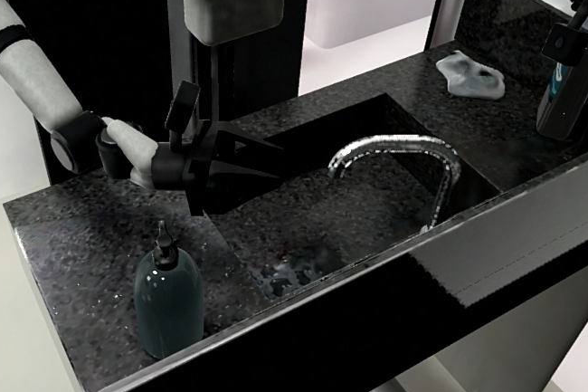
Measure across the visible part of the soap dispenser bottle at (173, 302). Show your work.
True size ≈ 7.6 cm
Endpoints: (134, 307), (203, 299)
Size in pixels = sqrt((203 - 134)^2 + (307 - 299)^2) = 69 px
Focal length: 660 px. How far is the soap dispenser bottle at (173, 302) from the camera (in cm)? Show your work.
Distance = focal length * true size / size in pixels = 660 * 7.6 / 69 = 72.7 cm
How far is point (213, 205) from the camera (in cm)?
73.8
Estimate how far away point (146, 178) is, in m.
0.768
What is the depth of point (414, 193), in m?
1.125
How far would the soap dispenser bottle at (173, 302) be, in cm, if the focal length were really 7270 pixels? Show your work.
Distance = focal length * true size / size in pixels = 7270 * 7.6 / 69 = 800.8 cm
